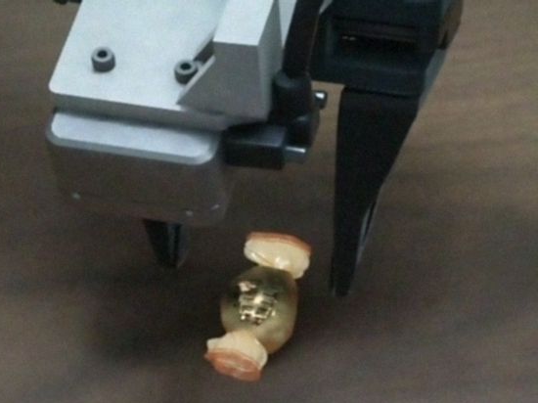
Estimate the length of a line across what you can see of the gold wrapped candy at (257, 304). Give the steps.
Physical size ≈ 2.1 cm
Endpoints: (224, 293), (295, 317)
Size in pixels = √((295 - 224)² + (317 - 293)²) = 75 px
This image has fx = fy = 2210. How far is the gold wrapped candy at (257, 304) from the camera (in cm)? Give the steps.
Distance = focal length × physical size / size in pixels = 2210 × 2.1 / 75 = 61.9 cm
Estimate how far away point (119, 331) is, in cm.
63.5
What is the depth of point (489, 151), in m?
0.680
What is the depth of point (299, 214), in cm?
66.5
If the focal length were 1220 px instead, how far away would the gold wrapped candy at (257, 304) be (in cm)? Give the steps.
Distance = focal length × physical size / size in pixels = 1220 × 2.1 / 75 = 34.2 cm
